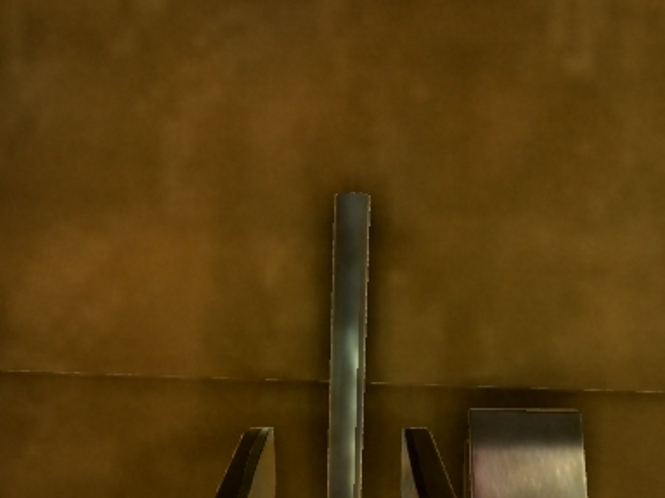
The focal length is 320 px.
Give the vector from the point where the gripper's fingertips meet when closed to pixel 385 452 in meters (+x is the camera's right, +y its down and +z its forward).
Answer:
(0.016, 0.010, 0.017)

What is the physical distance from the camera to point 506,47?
0.097m

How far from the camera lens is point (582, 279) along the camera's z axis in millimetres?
95

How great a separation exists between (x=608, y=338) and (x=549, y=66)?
0.086m

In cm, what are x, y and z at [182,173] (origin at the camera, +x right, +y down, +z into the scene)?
(-4.6, -2.3, 10.1)

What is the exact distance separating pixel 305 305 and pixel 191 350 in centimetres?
3.8

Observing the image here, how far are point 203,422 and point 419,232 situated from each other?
0.302ft

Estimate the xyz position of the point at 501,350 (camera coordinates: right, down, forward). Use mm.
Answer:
(52, 31, 96)

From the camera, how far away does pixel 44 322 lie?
0.103m

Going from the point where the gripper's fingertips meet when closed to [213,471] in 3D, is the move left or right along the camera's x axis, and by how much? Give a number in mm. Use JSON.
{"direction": "left", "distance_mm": 39}

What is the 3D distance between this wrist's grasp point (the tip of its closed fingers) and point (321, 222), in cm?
6.5

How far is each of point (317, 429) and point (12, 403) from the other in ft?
0.323

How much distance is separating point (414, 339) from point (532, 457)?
45 millimetres

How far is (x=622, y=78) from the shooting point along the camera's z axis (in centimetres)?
9.5

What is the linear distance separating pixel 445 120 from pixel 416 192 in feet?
0.080

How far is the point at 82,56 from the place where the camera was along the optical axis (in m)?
0.103

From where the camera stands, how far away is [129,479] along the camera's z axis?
106mm

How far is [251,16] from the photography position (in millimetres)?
100

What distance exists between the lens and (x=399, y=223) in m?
0.098

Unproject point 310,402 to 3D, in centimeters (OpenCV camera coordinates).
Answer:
(-0.7, 4.9, 10.3)

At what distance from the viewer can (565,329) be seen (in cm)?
9.6
